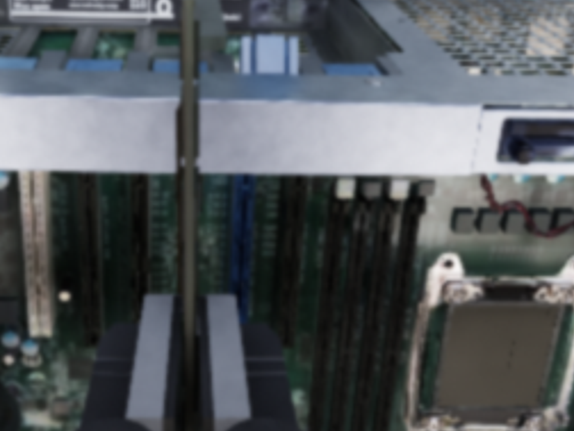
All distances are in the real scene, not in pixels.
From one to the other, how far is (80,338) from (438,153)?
229 mm

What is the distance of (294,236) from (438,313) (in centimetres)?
7.8

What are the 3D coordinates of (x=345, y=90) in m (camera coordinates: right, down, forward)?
(0.012, -0.027, 0.185)

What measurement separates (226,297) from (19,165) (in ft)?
0.189

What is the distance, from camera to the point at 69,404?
0.378 metres

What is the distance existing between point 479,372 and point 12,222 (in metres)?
0.216

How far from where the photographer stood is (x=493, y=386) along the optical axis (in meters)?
0.399

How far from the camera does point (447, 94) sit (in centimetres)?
18.6

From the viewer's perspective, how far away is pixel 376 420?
1.304 ft

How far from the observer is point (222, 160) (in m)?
0.178

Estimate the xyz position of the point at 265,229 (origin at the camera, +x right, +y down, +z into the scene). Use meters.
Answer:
(-0.009, 0.006, 0.353)

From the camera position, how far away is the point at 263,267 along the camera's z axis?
36.1cm

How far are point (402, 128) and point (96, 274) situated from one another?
0.638 ft

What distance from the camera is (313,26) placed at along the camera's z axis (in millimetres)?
317

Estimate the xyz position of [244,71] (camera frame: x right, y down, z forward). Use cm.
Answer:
(-1.0, -3.3, 19.2)

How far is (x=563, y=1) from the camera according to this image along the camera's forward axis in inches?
11.29

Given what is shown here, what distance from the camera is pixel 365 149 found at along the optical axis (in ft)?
0.593
